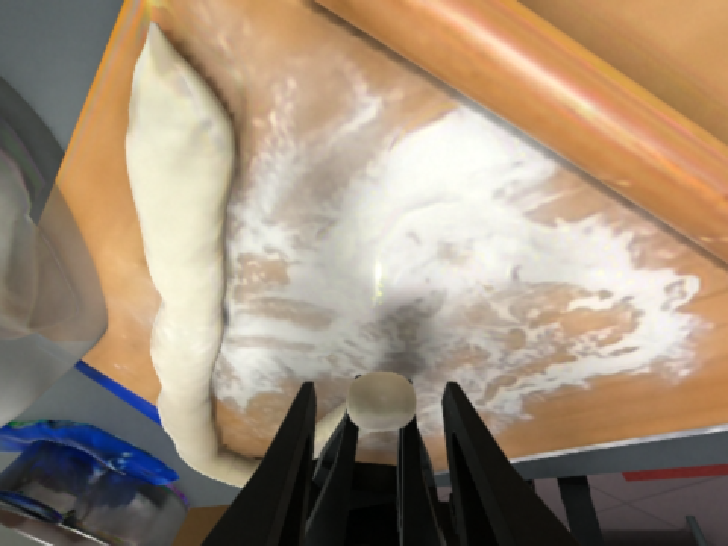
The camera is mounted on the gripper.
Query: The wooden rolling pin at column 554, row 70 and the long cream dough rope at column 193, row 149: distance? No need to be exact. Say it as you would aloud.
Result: Twelve centimetres
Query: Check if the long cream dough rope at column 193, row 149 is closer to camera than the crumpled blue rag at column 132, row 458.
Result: Yes
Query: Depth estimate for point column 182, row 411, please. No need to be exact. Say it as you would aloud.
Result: Twenty-six centimetres
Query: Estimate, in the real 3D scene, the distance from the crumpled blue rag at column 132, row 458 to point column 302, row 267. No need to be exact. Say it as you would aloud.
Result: Forty-seven centimetres
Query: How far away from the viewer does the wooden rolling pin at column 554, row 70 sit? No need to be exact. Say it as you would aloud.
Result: Nine centimetres
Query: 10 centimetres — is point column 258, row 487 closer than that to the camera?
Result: Yes
